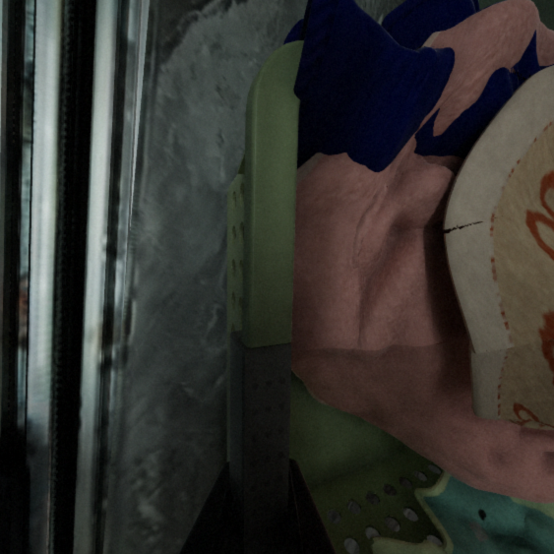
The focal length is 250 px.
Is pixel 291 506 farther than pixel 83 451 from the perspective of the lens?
No

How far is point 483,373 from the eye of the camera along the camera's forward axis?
0.076 m

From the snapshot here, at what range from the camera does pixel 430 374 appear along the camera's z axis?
0.313 ft

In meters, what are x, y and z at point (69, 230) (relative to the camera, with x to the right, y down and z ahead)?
(-0.108, -0.024, 0.126)

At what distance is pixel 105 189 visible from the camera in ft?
0.422

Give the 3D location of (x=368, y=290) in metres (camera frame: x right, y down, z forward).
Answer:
(0.032, 0.005, 0.090)

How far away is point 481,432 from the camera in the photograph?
122 mm

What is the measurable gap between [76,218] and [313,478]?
0.214 m

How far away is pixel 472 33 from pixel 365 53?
0.030m

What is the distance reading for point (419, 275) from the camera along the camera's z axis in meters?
0.081

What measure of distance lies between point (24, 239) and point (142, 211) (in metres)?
0.053

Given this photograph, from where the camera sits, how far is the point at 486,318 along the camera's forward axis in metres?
0.068

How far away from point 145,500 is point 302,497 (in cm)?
12.5

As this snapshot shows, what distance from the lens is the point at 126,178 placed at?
13.9 cm

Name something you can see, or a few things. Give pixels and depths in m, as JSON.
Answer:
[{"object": "blue towel", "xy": [380, 88], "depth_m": 0.056}]

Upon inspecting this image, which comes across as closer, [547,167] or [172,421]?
[547,167]

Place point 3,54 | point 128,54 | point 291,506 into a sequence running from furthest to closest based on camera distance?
point 128,54 → point 3,54 → point 291,506

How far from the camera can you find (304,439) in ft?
0.537
